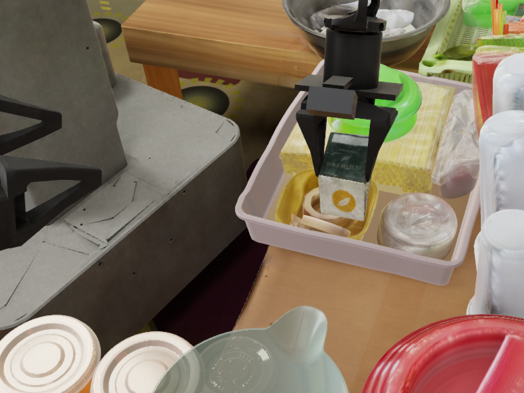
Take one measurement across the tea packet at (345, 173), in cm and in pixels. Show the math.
Physical size ≈ 9.4 cm
Edges: (339, 216), (351, 134)
Size in pixels = √((351 - 339)² + (216 - 134)²) = 83 px
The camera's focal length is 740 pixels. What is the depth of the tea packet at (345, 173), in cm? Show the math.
Depth = focal length × physical size / size in pixels = 740 × 9.4 / 83 = 83.8 cm
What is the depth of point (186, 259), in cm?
118.1
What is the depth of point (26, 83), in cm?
92.8
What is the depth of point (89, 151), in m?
1.06
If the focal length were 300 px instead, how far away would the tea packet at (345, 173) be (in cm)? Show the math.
Depth = focal length × physical size / size in pixels = 300 × 9.4 / 83 = 34.0 cm
